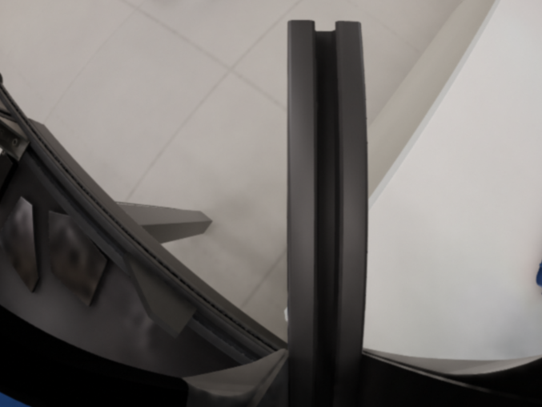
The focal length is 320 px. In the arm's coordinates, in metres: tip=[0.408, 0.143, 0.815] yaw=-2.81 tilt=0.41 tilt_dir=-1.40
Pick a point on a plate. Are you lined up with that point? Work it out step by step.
Plate: at (22, 255)
Going straight down, the gripper lands at: (276, 232)
Gap right in the image ≈ -0.231 m
Gap up in the image ≈ 0.008 m (measured parallel to the ground, though from here the point appears below the landing spot)
Image right, in the arm's axes = (cos(yaw), sin(yaw)) = (cos(-2.81), sin(-2.81)) = (-0.946, -0.326)
Image up, in the arm's axes = (-sin(yaw), cos(yaw)) = (0.326, -0.946)
Move = gap right · image right + gap up · image up = -0.231 · (-0.946, -0.326) + 0.008 · (0.326, -0.946) = (0.221, 0.068) m
New position = tip + move = (0.408, 0.143) + (0.221, 0.068) = (0.629, 0.211) m
Length of the move = √(0.221² + 0.068²) = 0.231 m
Lined up (within 0.02 m)? 0.231 ≥ 0.02, so no
